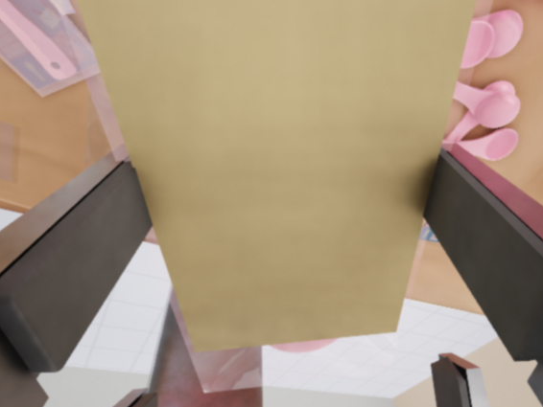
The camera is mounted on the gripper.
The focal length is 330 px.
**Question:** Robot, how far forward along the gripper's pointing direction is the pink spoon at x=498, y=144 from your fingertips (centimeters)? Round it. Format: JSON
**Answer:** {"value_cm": 26}

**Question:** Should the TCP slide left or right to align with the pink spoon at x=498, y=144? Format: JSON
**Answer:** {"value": "right"}

